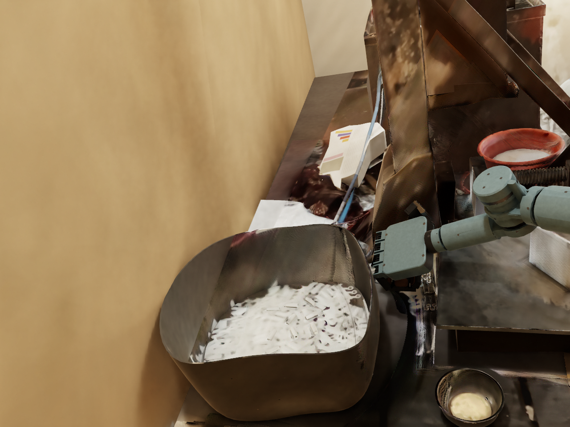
The estimated depth of the dark basin near (212, 268) from the camera is 104.4 centimeters.
In camera coordinates, the spot at pixel (271, 241) has a depth of 106.4 centimeters.
Straight-line distance, the small bowl near (459, 400) to the hose near (355, 178): 55.5 centimeters.
